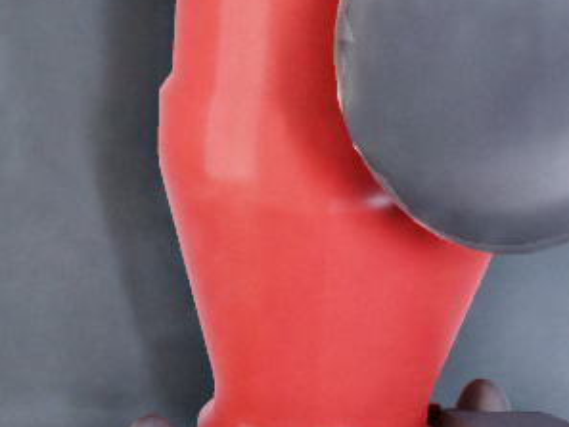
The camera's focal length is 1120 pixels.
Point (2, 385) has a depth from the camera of 10.9 cm.
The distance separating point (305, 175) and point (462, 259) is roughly 1.4 cm.
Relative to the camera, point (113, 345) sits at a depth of 10.7 cm.
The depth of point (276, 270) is 7.8 cm.
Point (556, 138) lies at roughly 6.3 cm from the camera.
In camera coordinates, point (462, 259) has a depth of 8.0 cm.
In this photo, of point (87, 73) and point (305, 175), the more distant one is point (87, 73).
